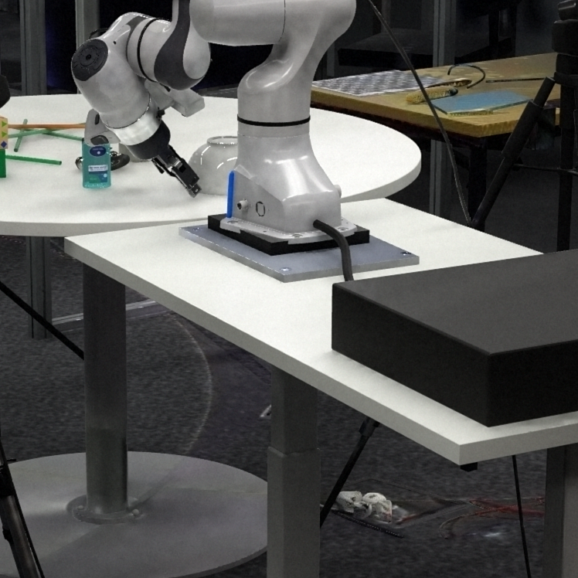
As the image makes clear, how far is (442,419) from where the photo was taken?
2.448 meters

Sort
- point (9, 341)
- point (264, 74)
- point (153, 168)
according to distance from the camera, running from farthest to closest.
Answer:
point (9, 341) → point (153, 168) → point (264, 74)

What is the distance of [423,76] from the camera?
15.701ft

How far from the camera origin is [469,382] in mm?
2440

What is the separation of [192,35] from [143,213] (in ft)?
1.025

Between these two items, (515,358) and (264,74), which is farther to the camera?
(264,74)

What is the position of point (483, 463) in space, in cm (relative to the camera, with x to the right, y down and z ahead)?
(40.9, 36.7, 447.2)

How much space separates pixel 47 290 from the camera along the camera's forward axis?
209.29 inches

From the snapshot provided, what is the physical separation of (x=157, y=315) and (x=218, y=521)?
1515 mm

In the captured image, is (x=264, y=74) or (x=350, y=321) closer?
(x=350, y=321)

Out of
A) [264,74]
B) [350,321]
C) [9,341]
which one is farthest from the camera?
[9,341]

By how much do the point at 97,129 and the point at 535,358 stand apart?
1.223m

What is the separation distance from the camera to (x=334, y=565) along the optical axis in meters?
3.928

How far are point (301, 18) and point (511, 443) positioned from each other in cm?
98.8

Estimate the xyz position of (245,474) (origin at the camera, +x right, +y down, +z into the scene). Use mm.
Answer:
(-90, 380, 4363)

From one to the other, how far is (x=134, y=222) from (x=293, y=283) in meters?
0.452

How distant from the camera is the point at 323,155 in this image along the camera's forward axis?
12.834 ft

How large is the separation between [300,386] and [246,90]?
1.531ft

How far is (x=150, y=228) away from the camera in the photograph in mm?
3356

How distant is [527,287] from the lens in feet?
8.779

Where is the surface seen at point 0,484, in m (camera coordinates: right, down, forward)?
(-0.402, 0.273, 2.954)

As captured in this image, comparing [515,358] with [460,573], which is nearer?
[515,358]

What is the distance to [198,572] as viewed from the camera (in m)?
3.862
